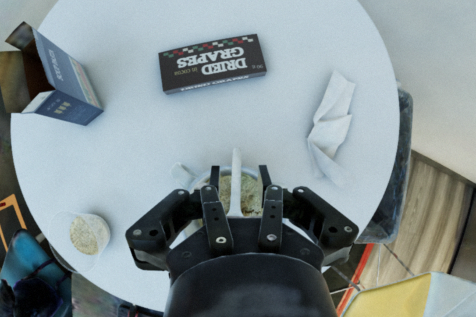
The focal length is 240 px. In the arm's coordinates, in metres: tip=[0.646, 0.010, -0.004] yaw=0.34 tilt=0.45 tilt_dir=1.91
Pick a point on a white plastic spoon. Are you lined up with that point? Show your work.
White plastic spoon: at (236, 156)
Where the gripper would land: (237, 173)
Error right in the picture ≈ -0.002 m
Error up in the picture ≈ 0.018 m
Picture right, in the arm's axes = (cos(yaw), sin(yaw)) = (cos(0.34), sin(0.34)) = (0.943, 0.333)
Picture up, in the arm's axes = (-sin(yaw), cos(yaw)) = (-0.333, 0.943)
Move = error right * picture right + error up * picture up = -0.002 * (0.943, 0.333) + 0.018 * (-0.333, 0.943) = (-0.008, 0.016) m
New position = tip + move = (0.646, 0.010) + (-0.008, 0.016) = (0.638, 0.026) m
Distance to move = sqrt((-0.008)^2 + 0.016^2) = 0.018 m
Lined up (within 0.02 m)? 0.018 < 0.02, so yes
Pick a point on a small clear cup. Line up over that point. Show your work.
Small clear cup: at (57, 232)
Where the gripper would land: (237, 173)
Error right in the picture ≈ -0.270 m
Error up in the picture ≈ -0.102 m
Picture right, in the arm's axes = (cos(yaw), sin(yaw)) = (cos(0.34), sin(0.34)) = (0.943, 0.333)
Picture up, in the arm's axes = (-sin(yaw), cos(yaw)) = (-0.333, 0.943)
Move = error right * picture right + error up * picture up = -0.270 * (0.943, 0.333) + (-0.102) * (-0.333, 0.943) = (-0.221, -0.186) m
New position = tip + move = (0.646, 0.010) + (-0.221, -0.186) = (0.425, -0.176) m
Distance to move = sqrt((-0.221)^2 + (-0.186)^2) = 0.289 m
Lined up to begin with (within 0.02 m)? 0.289 >= 0.02, so no
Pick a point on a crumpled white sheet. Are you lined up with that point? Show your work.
Crumpled white sheet: at (323, 149)
Where the gripper would land: (237, 173)
Error right in the picture ≈ 0.133 m
Error up in the picture ≈ 0.030 m
Picture right, in the arm's axes = (cos(yaw), sin(yaw)) = (cos(0.34), sin(0.34)) = (0.943, 0.333)
Picture up, in the arm's axes = (-sin(yaw), cos(yaw)) = (-0.333, 0.943)
Move = error right * picture right + error up * picture up = 0.133 * (0.943, 0.333) + 0.030 * (-0.333, 0.943) = (0.115, 0.073) m
New position = tip + move = (0.646, 0.010) + (0.115, 0.073) = (0.761, 0.083) m
Distance to move = sqrt(0.115^2 + 0.073^2) = 0.136 m
Lined up (within 0.02 m)? 0.136 >= 0.02, so no
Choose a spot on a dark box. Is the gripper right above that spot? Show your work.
Dark box: at (238, 62)
Where the gripper would land: (237, 173)
Error right in the picture ≈ 0.003 m
Error up in the picture ≈ 0.157 m
Picture right, in the arm's axes = (cos(yaw), sin(yaw)) = (cos(0.34), sin(0.34)) = (0.943, 0.333)
Picture up, in the arm's axes = (-sin(yaw), cos(yaw)) = (-0.333, 0.943)
Move = error right * picture right + error up * picture up = 0.003 * (0.943, 0.333) + 0.157 * (-0.333, 0.943) = (-0.049, 0.149) m
New position = tip + move = (0.646, 0.010) + (-0.049, 0.149) = (0.597, 0.159) m
Distance to move = sqrt((-0.049)^2 + 0.149^2) = 0.157 m
Lined up (within 0.02 m)? 0.157 >= 0.02, so no
